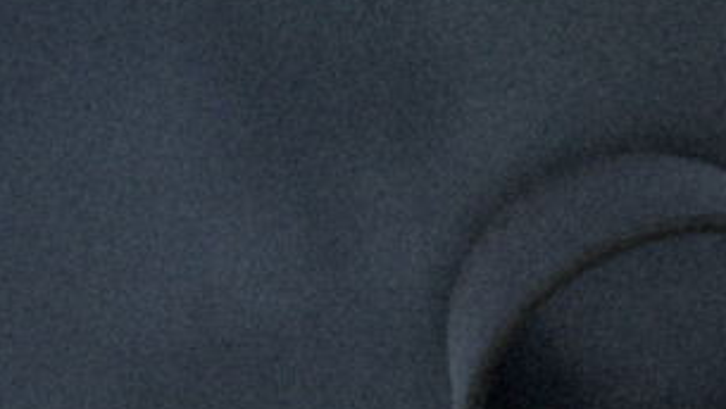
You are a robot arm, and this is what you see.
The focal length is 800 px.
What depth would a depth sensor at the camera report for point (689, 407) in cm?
The camera is 18.3 centimeters from point (689, 407).
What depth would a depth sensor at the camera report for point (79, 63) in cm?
The camera is 17.0 centimeters from point (79, 63).
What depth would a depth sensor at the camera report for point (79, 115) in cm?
The camera is 17.4 centimeters from point (79, 115).
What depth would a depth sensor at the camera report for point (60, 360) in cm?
The camera is 19.0 centimeters from point (60, 360).
